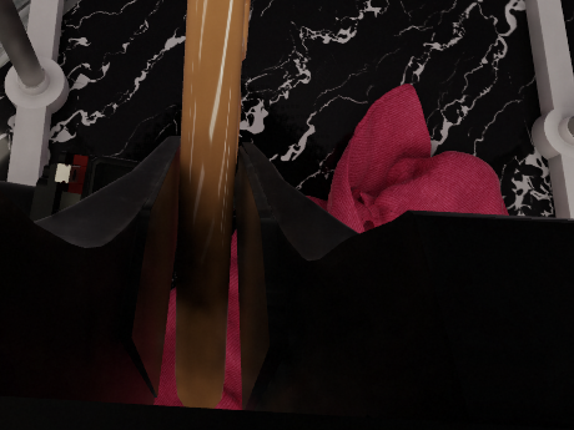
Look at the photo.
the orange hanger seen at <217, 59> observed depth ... 114 mm
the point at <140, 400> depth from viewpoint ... 102 mm
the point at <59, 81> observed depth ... 500 mm
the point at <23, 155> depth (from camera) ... 481 mm
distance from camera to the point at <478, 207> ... 555 mm
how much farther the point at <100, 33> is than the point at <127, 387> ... 455 mm
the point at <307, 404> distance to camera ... 69 mm
